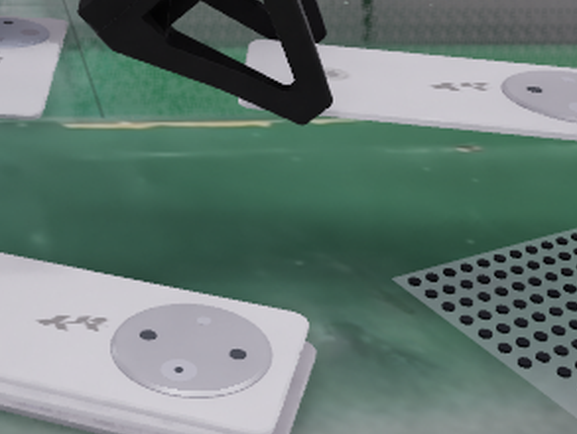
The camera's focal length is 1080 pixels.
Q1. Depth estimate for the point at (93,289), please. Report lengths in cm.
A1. 38.9

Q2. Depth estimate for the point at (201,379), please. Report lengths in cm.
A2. 34.5

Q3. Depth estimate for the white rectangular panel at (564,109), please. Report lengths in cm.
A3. 39.7

